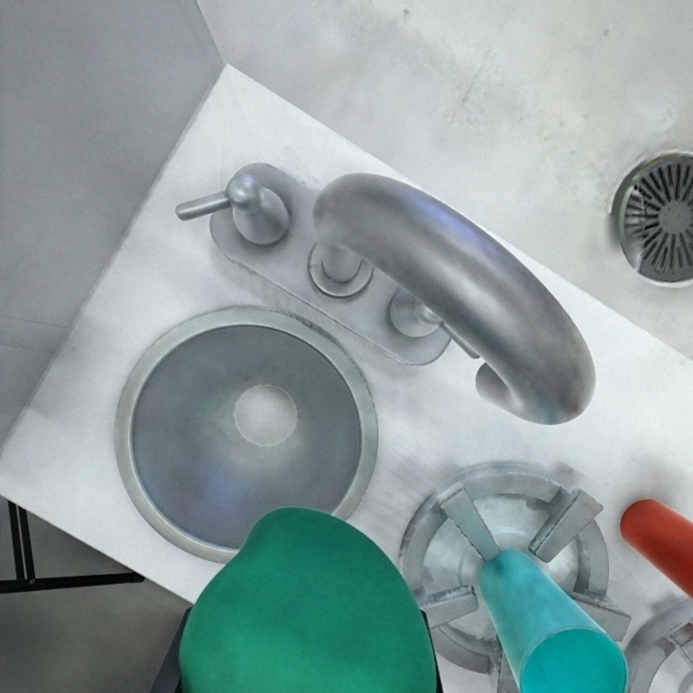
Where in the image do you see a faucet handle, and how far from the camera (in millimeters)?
(254, 206), 170 millimeters

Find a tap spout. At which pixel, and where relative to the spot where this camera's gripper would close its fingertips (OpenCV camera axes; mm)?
(491, 281), offset (38, -93, -39)

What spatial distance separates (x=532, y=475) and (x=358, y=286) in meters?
0.16

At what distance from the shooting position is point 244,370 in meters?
0.29

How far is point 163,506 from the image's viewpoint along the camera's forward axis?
9.53 inches

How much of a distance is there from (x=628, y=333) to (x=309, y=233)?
0.21m

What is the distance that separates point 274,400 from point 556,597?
0.694 feet

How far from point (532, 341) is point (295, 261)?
0.17m

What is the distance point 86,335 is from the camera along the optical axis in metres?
0.23

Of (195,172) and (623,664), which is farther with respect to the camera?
(195,172)

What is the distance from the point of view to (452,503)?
0.22 m

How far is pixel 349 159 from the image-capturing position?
0.755ft

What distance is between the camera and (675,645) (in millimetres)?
229

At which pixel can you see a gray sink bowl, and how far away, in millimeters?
(292, 439), 299 millimeters

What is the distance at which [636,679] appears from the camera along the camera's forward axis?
0.24 m

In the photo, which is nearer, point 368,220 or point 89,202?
point 368,220

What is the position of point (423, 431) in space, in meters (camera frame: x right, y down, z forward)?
(0.049, 0.054, 0.240)

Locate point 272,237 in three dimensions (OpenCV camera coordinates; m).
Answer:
(-0.040, -0.058, 0.201)

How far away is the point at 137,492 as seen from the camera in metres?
0.24

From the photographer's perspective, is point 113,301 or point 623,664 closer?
point 623,664
